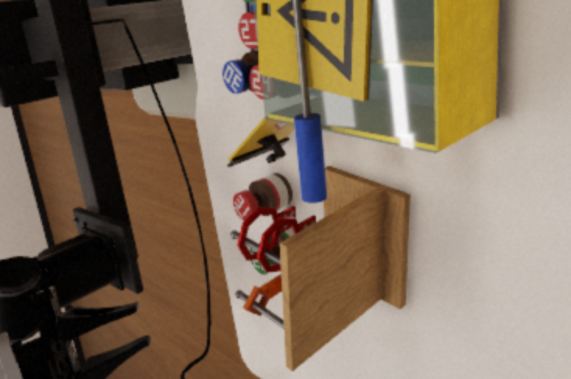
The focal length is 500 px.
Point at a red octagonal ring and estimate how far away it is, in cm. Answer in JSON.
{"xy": [271, 267], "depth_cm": 42.7}
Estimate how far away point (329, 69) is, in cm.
35.3
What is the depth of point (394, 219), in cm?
45.7
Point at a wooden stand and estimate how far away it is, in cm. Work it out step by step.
Pixel: (329, 257)
Edges: (284, 347), (399, 190)
Size in the image = sqrt((399 - 284)**2 + (347 - 190)**2) = 195 px
Actual size ~ 16.5 cm
Depth = focal length * actual size / size in the image = 500 * 16.5 / 195 = 42.3 cm
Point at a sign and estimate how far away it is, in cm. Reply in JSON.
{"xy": [335, 66], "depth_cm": 34.8}
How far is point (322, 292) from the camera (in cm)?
42.3
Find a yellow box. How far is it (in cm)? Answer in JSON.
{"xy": [458, 56], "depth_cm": 31.6}
